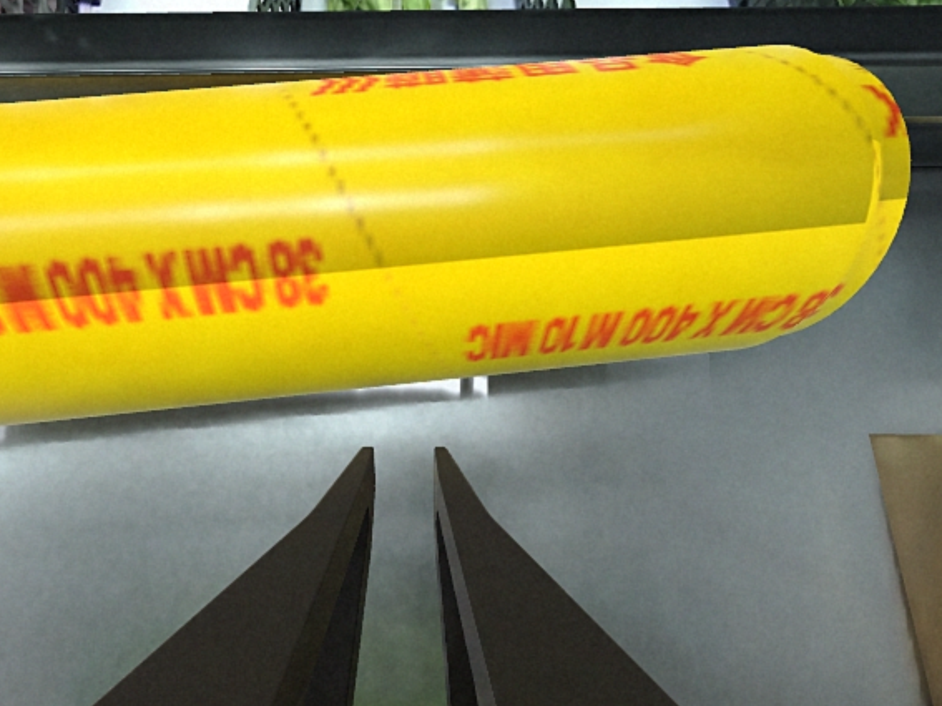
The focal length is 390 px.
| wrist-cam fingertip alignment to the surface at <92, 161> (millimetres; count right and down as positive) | -64, -74 |
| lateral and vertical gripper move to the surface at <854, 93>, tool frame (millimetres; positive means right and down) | +103, -87 |
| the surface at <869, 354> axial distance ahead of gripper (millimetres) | 69 |
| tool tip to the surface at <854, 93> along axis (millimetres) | 25 |
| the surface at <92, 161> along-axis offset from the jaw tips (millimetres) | 12 |
